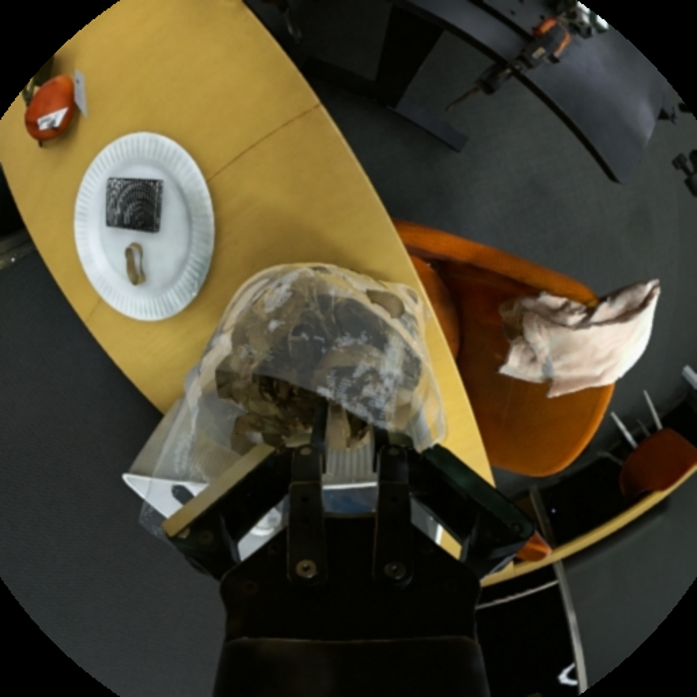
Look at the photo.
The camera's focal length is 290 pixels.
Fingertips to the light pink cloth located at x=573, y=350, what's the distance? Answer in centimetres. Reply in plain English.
Looks like 32.2 centimetres.
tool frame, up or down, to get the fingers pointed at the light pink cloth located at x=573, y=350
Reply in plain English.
Move the gripper down.
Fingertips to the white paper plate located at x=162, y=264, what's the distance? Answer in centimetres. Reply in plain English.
Looks like 27.8 centimetres.
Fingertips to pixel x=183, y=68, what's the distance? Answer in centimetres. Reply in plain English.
Looks like 36.2 centimetres.
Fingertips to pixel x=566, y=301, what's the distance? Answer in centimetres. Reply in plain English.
Looks like 32.6 centimetres.
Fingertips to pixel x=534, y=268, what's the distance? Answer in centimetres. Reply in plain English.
Looks like 32.8 centimetres.
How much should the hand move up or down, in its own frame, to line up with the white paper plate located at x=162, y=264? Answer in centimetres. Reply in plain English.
Move 8.0 centimetres up.
